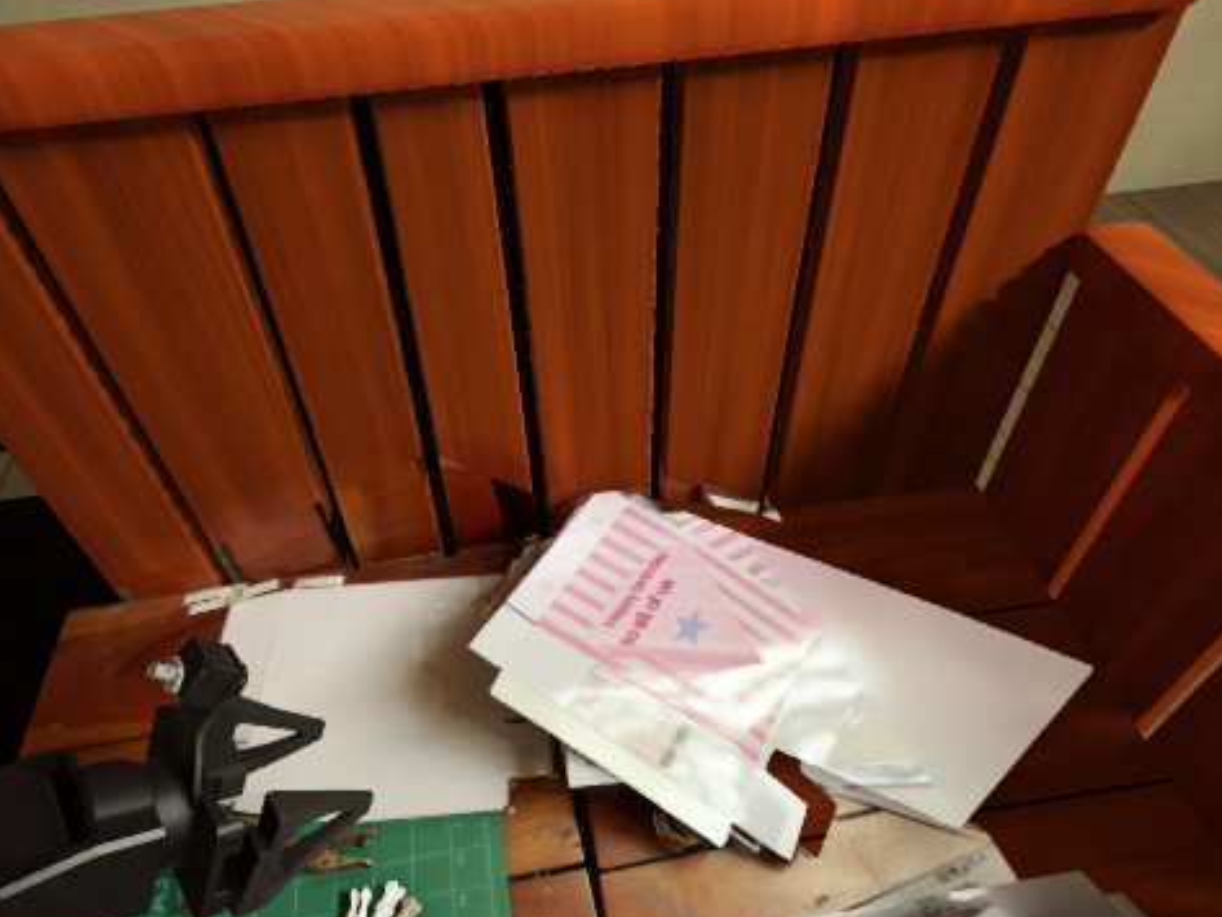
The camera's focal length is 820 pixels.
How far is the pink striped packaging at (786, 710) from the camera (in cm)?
56.5
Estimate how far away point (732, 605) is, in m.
0.629
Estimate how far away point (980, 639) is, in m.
0.617
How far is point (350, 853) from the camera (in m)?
0.554
